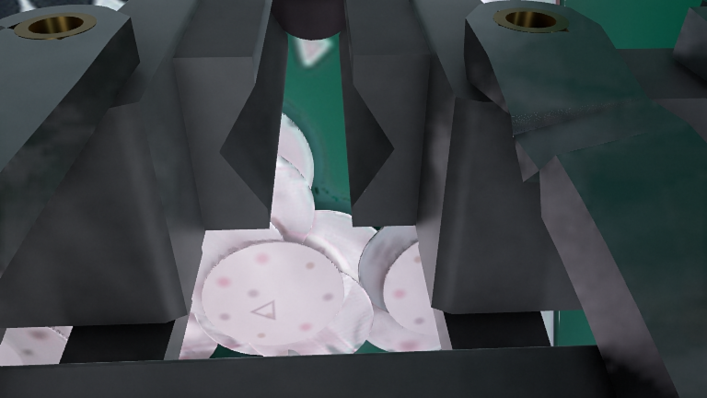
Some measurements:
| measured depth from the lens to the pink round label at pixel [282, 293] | 8.1 inches. |
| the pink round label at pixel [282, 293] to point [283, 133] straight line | 2.4 inches. |
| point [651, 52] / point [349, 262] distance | 6.4 inches. |
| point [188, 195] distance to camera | 2.4 inches. |
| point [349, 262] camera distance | 8.3 inches. |
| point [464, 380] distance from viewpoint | 1.0 inches. |
